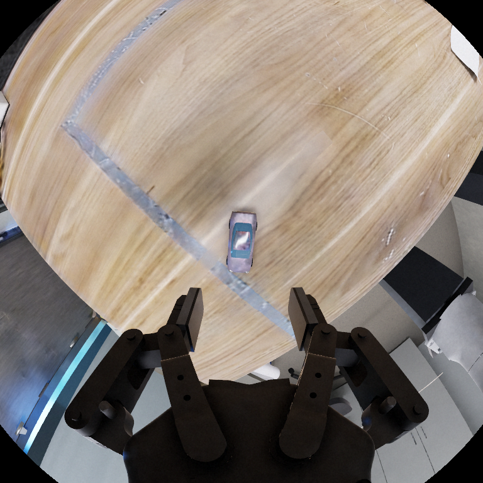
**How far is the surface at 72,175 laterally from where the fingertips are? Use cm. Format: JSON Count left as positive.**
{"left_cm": 22.3}

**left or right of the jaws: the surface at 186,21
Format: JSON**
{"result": "left"}

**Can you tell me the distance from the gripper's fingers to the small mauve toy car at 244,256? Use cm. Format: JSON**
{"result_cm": 9.5}

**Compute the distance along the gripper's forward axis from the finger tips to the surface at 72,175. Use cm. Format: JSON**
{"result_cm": 10.7}

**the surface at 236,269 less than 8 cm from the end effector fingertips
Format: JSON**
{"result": false}

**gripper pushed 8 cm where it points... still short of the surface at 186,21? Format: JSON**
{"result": true}

